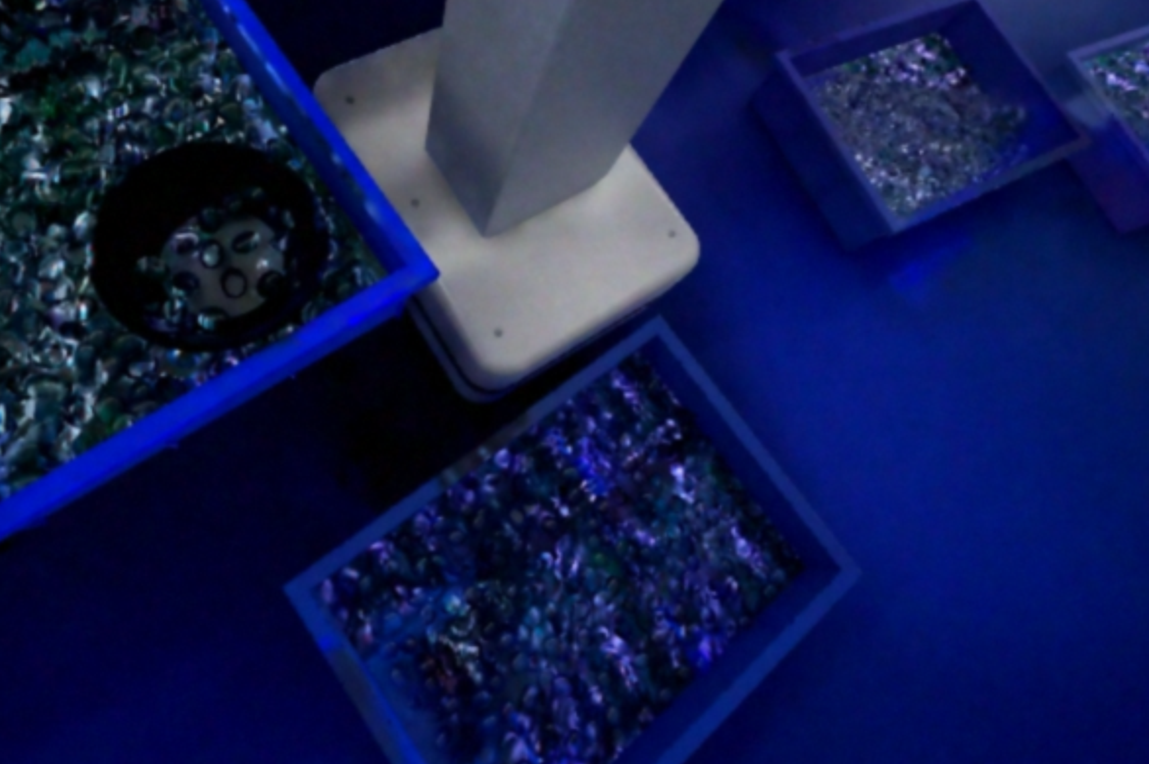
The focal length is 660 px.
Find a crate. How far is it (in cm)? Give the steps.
Pixel: (514, 635)
Edge pixels: (381, 750), (777, 464)
Size in the image = sqrt((777 - 381)^2 + (750 - 464)^2) = 488 px
Real size: about 59.9 cm
Distance from the camera = focal length * real size / size in the image = 660 * 59.9 / 488 = 81.0 cm
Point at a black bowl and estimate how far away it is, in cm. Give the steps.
Pixel: (151, 316)
Edge pixels: (86, 246), (328, 246)
Size in the image = 328 - 86 = 242 px
Real size: about 19.8 cm
Distance from the camera = focal length * real size / size in the image = 660 * 19.8 / 242 = 54.0 cm
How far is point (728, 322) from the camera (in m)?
1.27
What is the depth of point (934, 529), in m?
1.20
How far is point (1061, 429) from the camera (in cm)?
132.2
